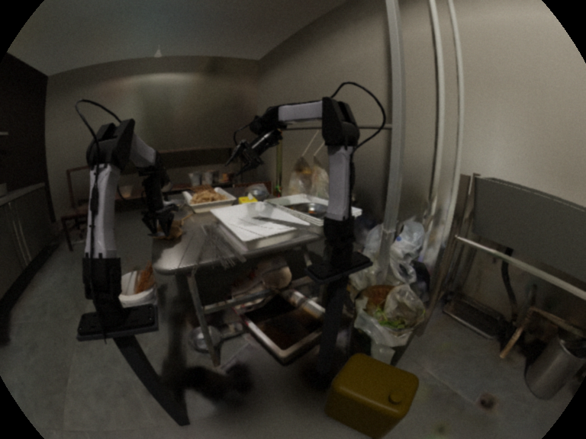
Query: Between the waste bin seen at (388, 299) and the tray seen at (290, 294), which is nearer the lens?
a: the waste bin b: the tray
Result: a
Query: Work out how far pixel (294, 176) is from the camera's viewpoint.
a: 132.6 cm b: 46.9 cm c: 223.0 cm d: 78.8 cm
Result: a
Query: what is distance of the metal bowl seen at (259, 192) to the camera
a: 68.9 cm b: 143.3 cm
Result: b
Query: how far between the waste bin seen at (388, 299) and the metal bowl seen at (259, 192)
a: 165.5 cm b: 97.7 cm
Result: b
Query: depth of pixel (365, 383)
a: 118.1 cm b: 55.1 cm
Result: b
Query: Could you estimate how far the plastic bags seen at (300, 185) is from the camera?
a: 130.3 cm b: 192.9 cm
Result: a
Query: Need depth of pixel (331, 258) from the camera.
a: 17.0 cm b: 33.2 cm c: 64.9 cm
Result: c
